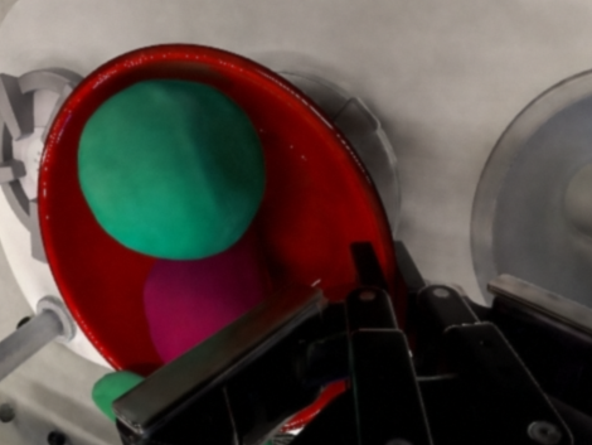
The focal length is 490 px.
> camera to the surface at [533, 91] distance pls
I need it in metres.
It's roughly 0.199 metres from the lens.
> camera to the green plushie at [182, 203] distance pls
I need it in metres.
It's roughly 0.149 metres from the lens.
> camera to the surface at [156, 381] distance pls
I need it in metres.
It's roughly 0.087 metres from the lens.
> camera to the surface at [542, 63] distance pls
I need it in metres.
It's roughly 0.194 metres from the lens.
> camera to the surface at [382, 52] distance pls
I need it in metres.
It's roughly 0.219 metres from the lens.
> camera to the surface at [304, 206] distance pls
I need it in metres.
It's roughly 0.206 metres from the lens.
